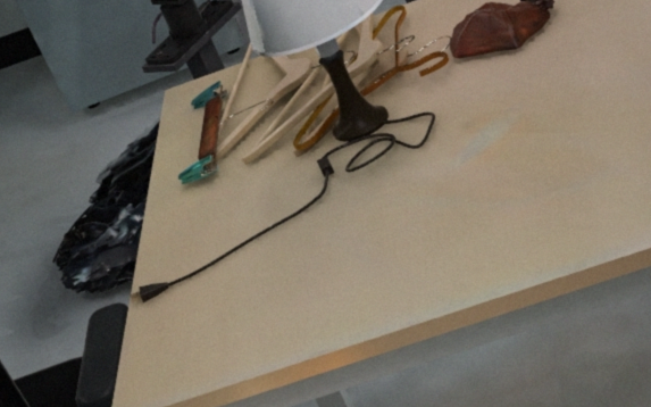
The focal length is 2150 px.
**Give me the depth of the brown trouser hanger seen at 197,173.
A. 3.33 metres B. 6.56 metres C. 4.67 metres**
A. 3.33 metres

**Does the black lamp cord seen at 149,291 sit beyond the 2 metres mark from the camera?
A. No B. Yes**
B. Yes

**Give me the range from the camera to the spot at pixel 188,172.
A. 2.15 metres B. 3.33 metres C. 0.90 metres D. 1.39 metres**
B. 3.33 metres

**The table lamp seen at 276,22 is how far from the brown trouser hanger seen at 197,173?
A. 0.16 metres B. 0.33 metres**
B. 0.33 metres

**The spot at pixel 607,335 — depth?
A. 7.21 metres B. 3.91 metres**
B. 3.91 metres

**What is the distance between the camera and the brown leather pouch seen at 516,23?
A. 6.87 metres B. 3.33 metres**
B. 3.33 metres

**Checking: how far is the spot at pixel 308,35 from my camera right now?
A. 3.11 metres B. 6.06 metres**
A. 3.11 metres

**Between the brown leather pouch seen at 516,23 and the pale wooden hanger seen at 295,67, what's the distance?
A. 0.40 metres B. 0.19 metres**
A. 0.40 metres

